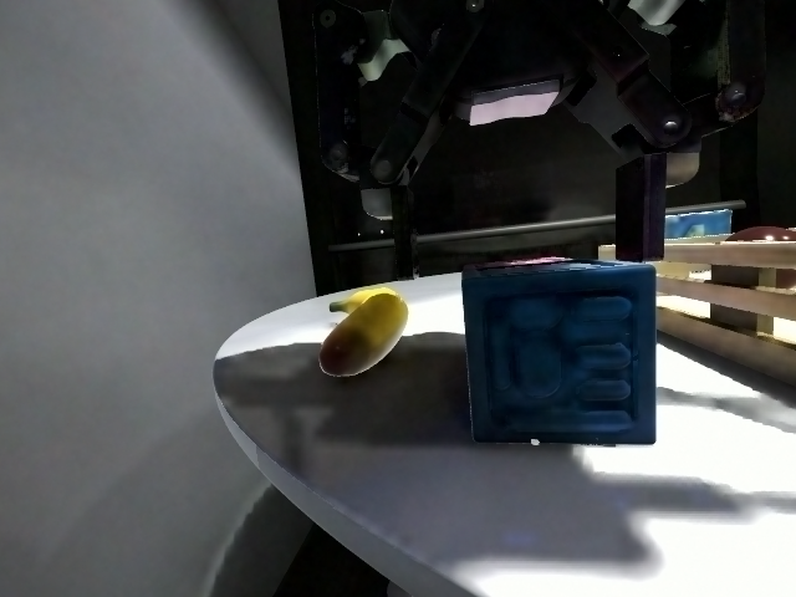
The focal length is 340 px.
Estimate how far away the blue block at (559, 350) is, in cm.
11.1
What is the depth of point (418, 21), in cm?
12.1
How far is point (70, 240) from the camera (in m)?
0.475
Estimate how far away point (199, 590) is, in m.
0.637
